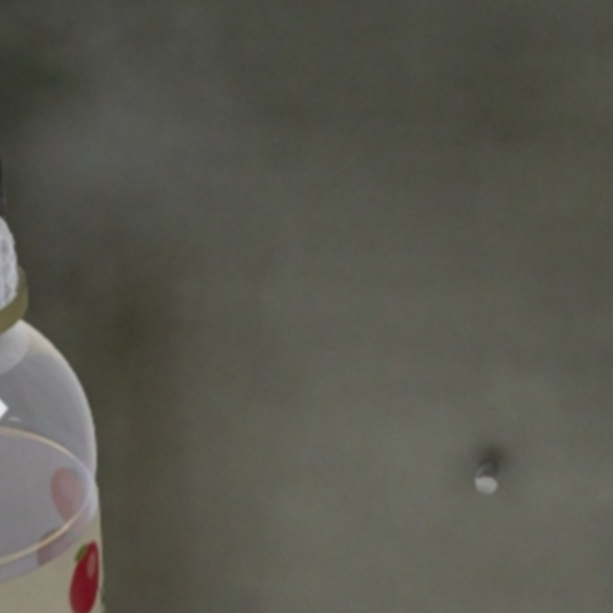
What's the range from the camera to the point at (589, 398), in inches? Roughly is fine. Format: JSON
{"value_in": 16}
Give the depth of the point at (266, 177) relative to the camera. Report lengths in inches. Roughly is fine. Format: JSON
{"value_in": 15}
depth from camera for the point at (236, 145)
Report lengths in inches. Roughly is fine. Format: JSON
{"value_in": 15}
